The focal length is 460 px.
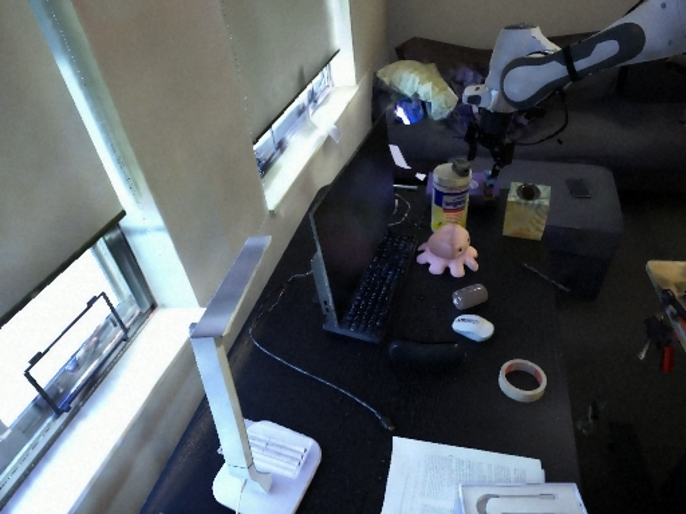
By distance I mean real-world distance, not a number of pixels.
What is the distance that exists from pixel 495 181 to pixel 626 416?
1.028m

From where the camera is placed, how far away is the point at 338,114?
2222mm

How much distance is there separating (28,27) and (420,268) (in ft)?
3.422

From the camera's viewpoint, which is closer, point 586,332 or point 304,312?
point 304,312

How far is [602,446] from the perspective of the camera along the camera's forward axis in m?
1.629

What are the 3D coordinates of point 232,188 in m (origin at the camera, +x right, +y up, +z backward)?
(-0.324, 0.202, -1.358)

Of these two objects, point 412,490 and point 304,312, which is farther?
point 304,312

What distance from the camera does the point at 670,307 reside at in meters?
1.141

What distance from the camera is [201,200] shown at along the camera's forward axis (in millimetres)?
1211

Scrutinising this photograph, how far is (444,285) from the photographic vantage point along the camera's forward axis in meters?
1.294

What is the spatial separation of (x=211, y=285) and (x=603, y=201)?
1733 millimetres

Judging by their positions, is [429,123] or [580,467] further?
[429,123]

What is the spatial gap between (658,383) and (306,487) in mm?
1590

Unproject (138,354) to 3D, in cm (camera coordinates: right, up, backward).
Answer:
(-50.2, -23.9, -113.8)

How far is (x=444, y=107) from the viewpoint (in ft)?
9.085

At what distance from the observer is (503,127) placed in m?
1.101

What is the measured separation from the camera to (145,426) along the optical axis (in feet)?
3.519
